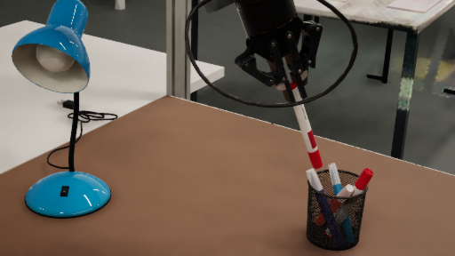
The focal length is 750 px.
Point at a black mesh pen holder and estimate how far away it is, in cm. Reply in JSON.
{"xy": [320, 241], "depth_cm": 113.7}
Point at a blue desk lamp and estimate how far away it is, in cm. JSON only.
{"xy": [35, 55], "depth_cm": 108.1}
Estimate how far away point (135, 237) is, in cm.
115.4
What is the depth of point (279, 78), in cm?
104.1
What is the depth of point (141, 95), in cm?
172.5
